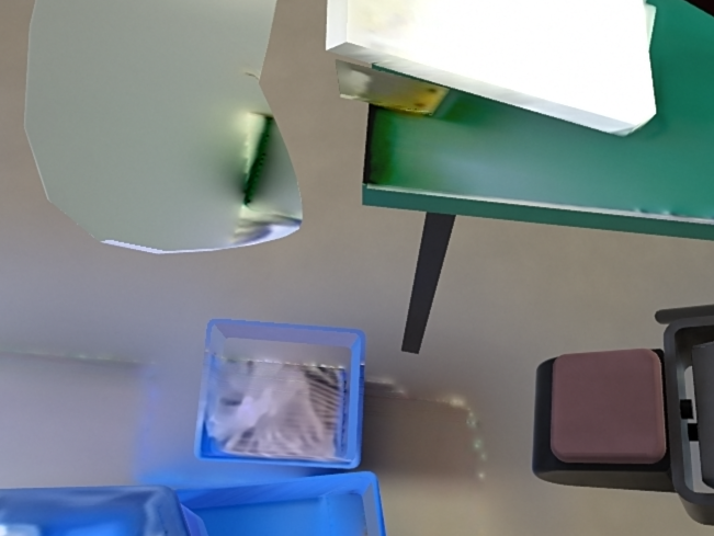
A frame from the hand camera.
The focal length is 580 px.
Relative to the camera, the point at (598, 45) sits at a depth of 63.2 cm.
The point at (658, 453) and the point at (347, 11) differ in depth, and the closer of them is the point at (658, 453).
The camera is separated from the point at (634, 114) by 58.8 cm.
Between the point at (459, 4) and the point at (634, 114), the distance is 22.7 cm.
In this image, the depth of the point at (597, 89) is roughly 60.4 cm.
